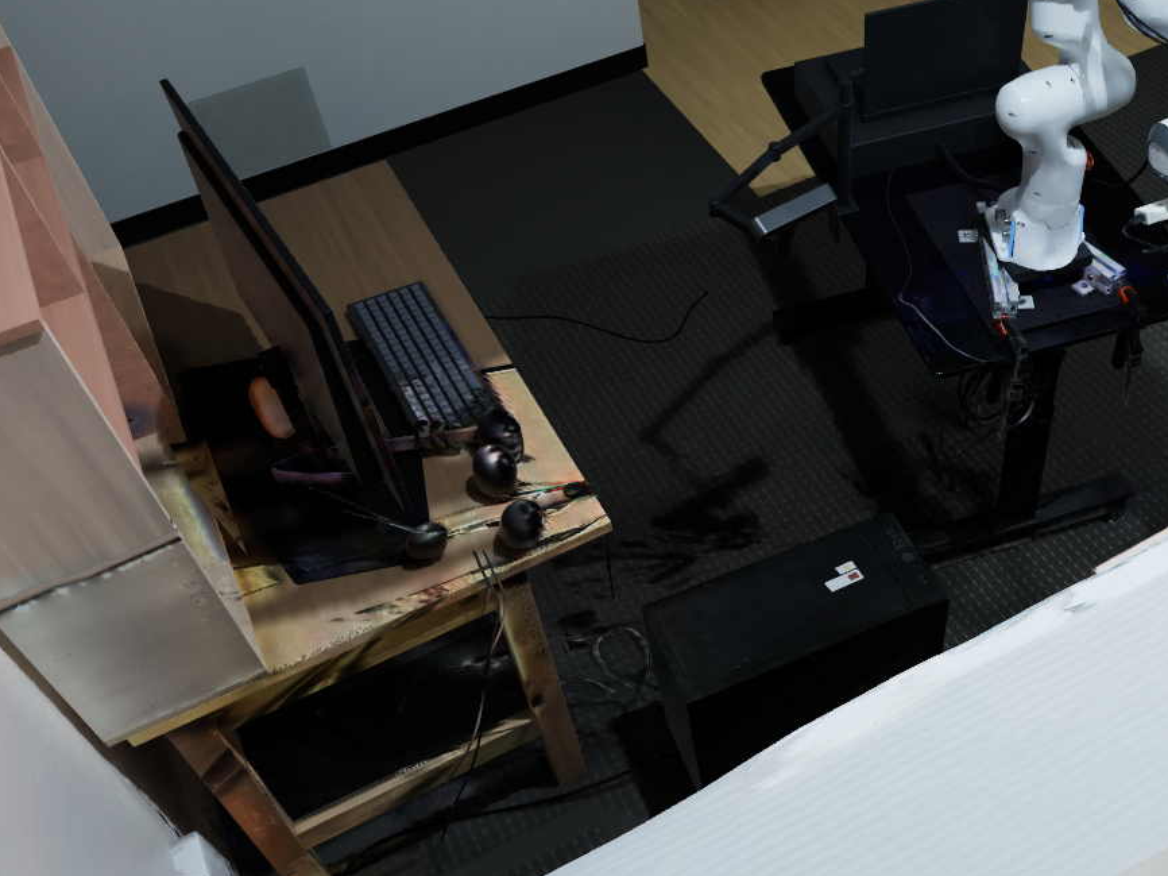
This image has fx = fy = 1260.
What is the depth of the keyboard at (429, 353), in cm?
250.5
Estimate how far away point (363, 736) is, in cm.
276.0
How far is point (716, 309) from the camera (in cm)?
359.3
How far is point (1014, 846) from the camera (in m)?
1.263
